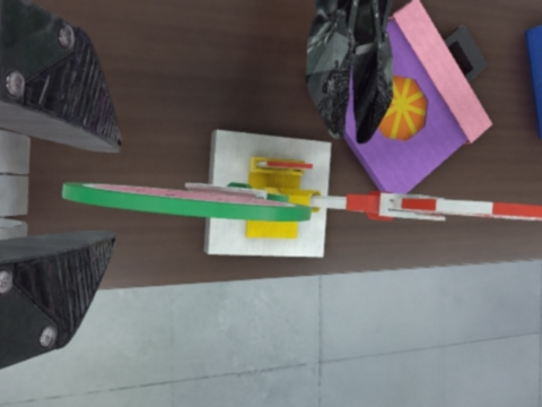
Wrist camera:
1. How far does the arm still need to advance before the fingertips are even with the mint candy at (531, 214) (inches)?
5.8 inches
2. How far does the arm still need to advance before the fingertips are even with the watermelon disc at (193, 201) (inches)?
2.2 inches
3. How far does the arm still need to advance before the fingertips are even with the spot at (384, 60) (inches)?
11.4 inches
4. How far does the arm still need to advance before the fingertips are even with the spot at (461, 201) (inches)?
6.0 inches
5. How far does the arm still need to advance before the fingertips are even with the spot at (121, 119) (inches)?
11.0 inches
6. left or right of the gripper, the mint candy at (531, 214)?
right
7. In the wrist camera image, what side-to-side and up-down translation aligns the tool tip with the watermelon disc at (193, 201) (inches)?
right: 0.5 inches, down: 0.1 inches
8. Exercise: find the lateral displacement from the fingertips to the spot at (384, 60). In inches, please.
right: 3.9 inches
